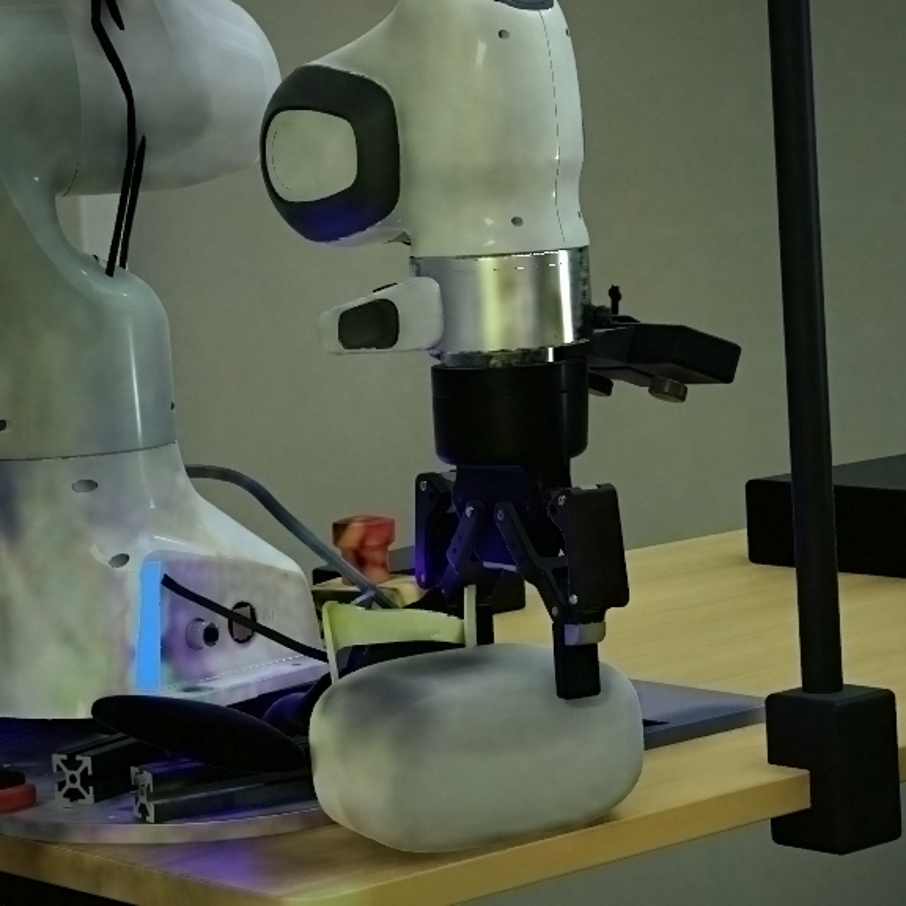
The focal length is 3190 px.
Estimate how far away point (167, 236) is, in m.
2.872
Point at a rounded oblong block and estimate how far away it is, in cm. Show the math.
Location: (456, 784)
Endpoints: (327, 656), (597, 817)
Apparent size = √((597 - 327)² + (817 - 656)²) = 314 px
Actual size ≈ 15.6 cm
Distance from the camera = focal length · actual size / apparent size = 3190 · 15.6 / 314 = 158.5 cm
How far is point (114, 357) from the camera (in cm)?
171.6
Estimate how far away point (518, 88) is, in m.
1.506
